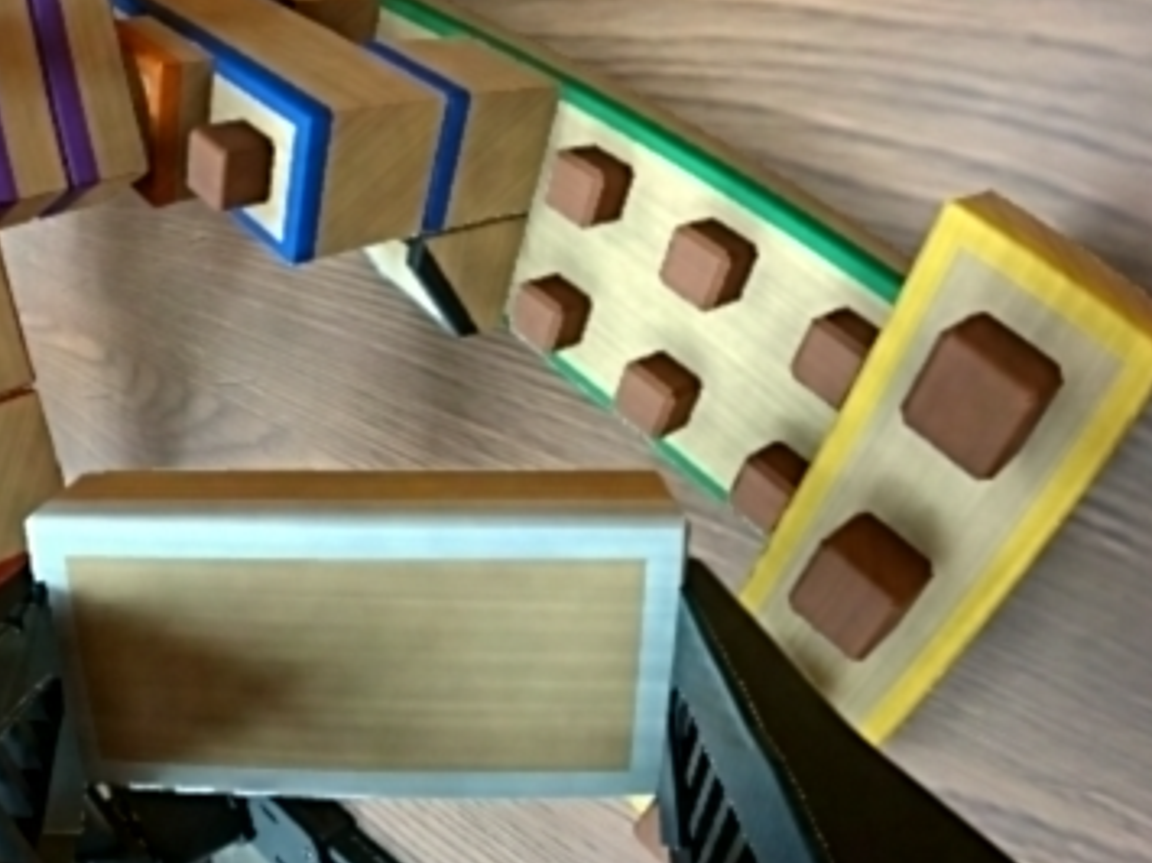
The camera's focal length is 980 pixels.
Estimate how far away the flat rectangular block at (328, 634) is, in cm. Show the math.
Physical size ≈ 6.1 cm
Opposite edges: (55, 634), (674, 634)
Size in the image = 674 − 55 = 619 px
Depth = focal length × physical size ÷ size in the image = 980 × 6.1 ÷ 619 = 9.7 cm
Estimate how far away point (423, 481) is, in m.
0.10
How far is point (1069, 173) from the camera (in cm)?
13.7
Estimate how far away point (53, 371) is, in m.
0.59
